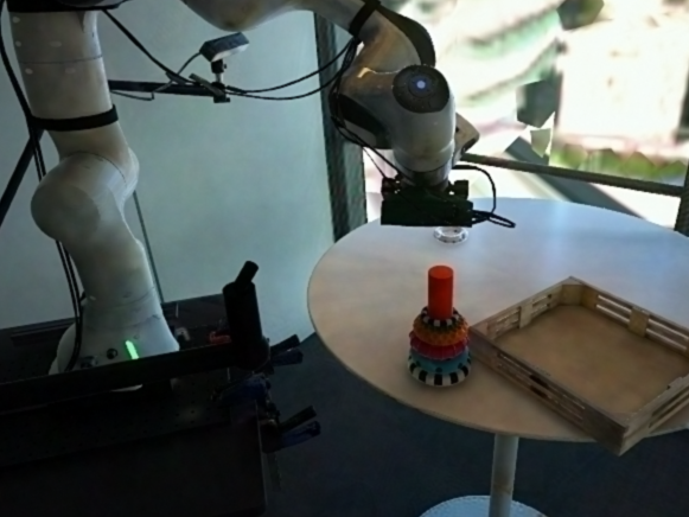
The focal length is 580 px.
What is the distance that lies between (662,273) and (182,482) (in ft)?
3.362

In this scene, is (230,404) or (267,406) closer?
(230,404)

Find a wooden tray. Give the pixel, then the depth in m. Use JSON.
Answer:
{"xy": [626, 403], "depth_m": 0.877}

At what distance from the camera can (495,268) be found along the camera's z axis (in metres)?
1.273

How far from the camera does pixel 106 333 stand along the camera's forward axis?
38.06 inches

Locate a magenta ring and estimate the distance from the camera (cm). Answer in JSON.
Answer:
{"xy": [423, 348], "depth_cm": 92.0}

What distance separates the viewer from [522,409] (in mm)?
886

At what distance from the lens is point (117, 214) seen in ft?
2.854

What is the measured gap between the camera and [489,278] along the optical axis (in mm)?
1239

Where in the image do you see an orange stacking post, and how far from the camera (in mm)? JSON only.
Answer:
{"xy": [438, 298], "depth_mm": 894}

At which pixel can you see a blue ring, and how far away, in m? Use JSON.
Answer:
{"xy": [455, 365], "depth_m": 0.924}

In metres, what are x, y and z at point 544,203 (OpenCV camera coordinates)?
(0.546, -0.150, 1.568)

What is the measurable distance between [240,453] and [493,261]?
27.79 inches

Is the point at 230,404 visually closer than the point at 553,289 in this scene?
Yes

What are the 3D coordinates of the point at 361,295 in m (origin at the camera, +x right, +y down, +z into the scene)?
(0.035, 0.078, 1.207)

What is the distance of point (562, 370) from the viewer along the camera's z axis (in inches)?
37.55

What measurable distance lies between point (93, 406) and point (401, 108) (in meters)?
0.745

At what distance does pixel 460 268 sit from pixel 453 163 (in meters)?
0.484

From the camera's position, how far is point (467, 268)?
4.201ft

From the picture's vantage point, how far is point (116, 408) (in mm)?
1005

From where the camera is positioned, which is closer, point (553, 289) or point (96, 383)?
point (96, 383)
